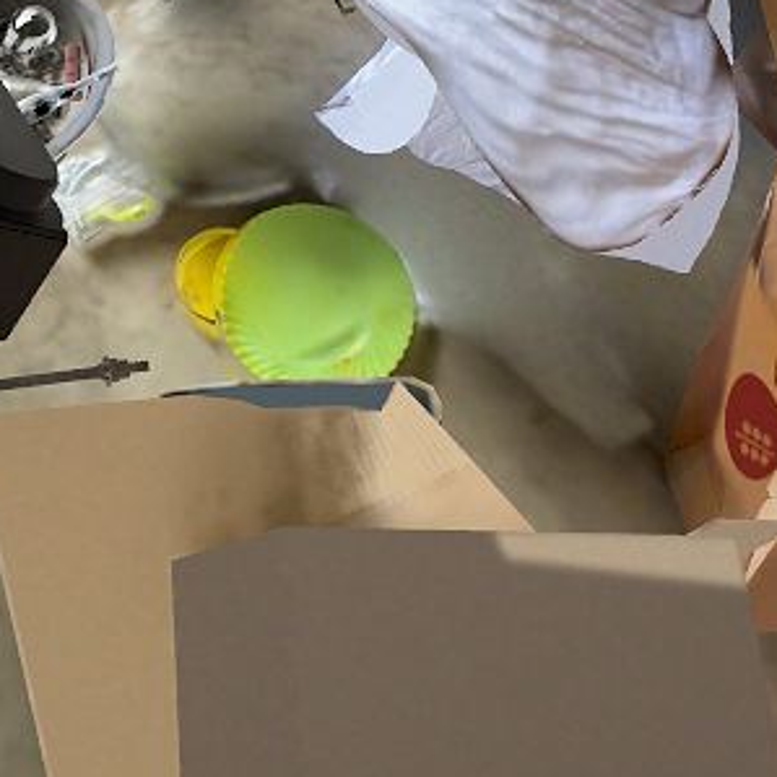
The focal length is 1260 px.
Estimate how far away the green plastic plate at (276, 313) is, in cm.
107.0
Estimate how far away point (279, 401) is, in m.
0.914
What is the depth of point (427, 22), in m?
0.881
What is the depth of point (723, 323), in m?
0.977
